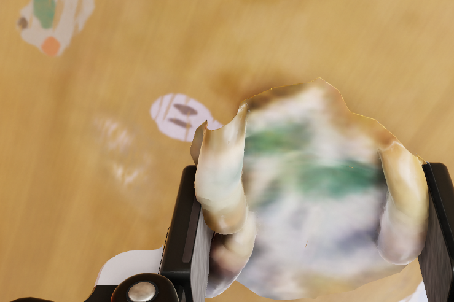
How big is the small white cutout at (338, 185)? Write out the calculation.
Real span ~ 5.1 cm
Edges: (196, 200), (425, 176)
Span in the image = sqrt((425 - 196)**2 + (200 - 176)**2) = 230 px
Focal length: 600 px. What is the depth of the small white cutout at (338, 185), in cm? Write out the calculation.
Distance from the camera = focal length * real span / span in the image = 600 * 5.1 / 230 = 13.3 cm
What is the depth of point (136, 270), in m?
0.12
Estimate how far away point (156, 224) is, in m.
0.20
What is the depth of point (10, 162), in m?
0.19
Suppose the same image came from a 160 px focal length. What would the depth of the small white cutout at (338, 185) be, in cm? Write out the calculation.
Distance from the camera = focal length * real span / span in the image = 160 * 5.1 / 230 = 3.5 cm
